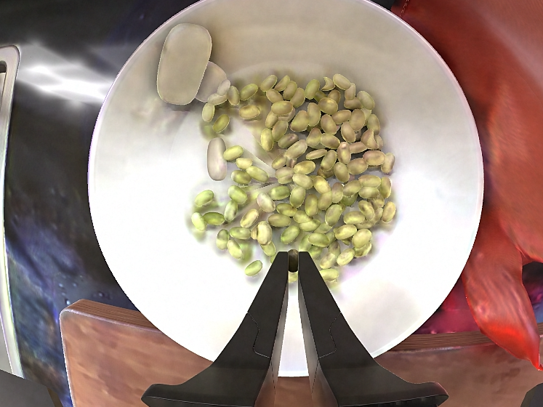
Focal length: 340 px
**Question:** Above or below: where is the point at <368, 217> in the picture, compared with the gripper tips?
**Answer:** above

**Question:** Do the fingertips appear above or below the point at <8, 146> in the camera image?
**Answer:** below

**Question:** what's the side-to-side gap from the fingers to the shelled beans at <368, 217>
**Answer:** right by 4.2 cm

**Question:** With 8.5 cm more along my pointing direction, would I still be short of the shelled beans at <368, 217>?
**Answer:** no

